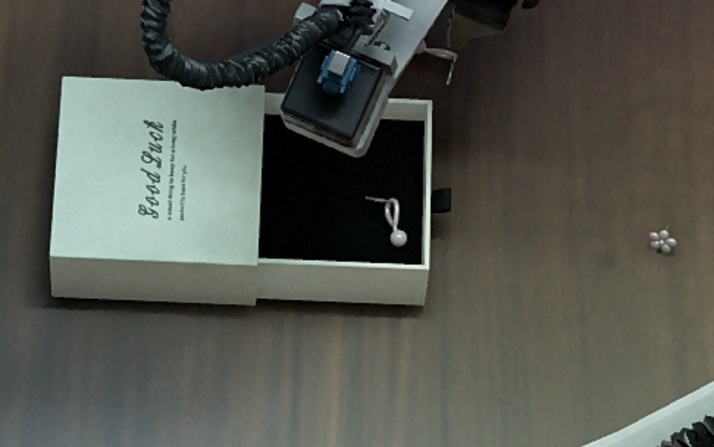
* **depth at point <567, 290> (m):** 1.41
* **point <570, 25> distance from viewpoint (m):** 1.46
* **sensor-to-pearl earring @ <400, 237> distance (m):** 1.38
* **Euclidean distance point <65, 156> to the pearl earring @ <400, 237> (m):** 0.13
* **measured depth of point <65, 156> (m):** 1.39
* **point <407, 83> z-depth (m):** 1.45
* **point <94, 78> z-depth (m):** 1.40
